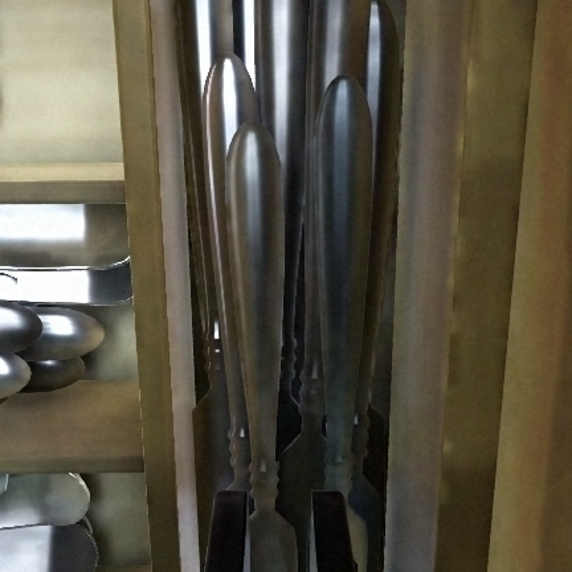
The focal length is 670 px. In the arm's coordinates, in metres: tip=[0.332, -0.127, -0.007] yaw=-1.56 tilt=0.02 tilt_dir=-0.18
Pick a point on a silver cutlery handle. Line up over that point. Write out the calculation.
Silver cutlery handle: pixel (262, 313)
Spot straight below the gripper: (277, 413)
Offset right in the picture ~ -0.004 m
Offset up in the picture ~ 0.034 m
Picture right, in the arm's axes = (cos(yaw), sin(yaw)) = (cos(-1.56), sin(-1.56)) = (0.011, -1.000)
Picture up, in the arm's axes = (-sin(yaw), cos(yaw)) = (1.000, 0.011)
Move = offset right * picture right + offset up * picture up = -0.004 * (0.011, -1.000) + 0.034 * (1.000, 0.011) = (0.034, 0.004) m
Target = tip + move = (0.332, -0.127) + (0.034, 0.004) = (0.366, -0.123) m
Distance to move = sqrt(0.034**2 + 0.004**2) = 0.034 m
Lined up before the move (within 0.02 m)? 0.034 >= 0.02, so no
